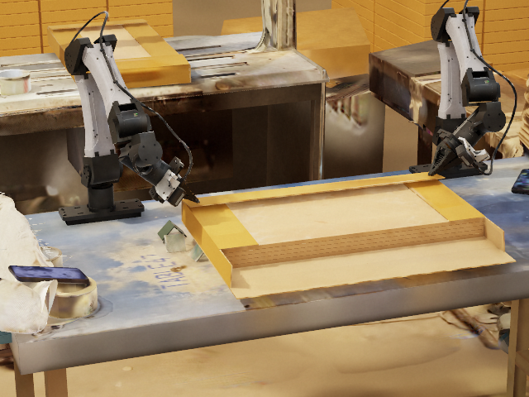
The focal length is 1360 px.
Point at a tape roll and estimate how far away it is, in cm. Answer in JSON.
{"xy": [12, 78], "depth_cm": 382.6}
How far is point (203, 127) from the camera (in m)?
4.13
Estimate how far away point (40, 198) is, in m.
4.42
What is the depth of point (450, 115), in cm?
345.8
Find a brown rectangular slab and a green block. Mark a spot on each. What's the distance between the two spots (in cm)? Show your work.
Brown rectangular slab: pixel (295, 255), depth ≈ 293.1 cm
Green block: pixel (173, 246), depth ≈ 307.7 cm
Gap in the image plane ≈ 27.2 cm
Depth gap = 307.7 − 293.1 = 14.6 cm
Straight-line distance = √(gap in the image plane² + depth gap²) = √(27.2² + 14.6²) = 30.9 cm
